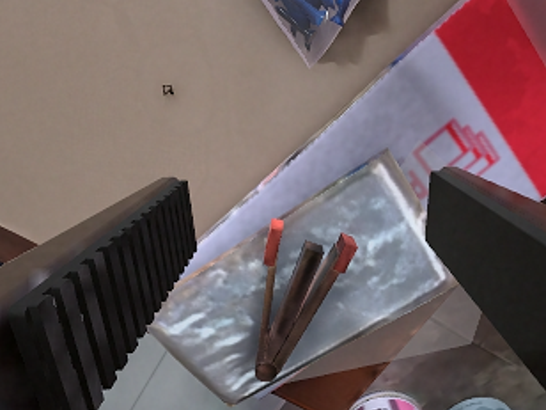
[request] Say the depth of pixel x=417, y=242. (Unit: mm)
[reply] roughly 201 mm
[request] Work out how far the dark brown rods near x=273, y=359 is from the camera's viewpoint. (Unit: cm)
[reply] roughly 20.7 cm
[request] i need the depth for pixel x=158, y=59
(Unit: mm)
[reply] roughly 198 mm
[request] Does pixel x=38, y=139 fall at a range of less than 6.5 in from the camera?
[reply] no
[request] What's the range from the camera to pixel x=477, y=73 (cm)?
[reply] roughly 18.5 cm
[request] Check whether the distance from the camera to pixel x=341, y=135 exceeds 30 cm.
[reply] no
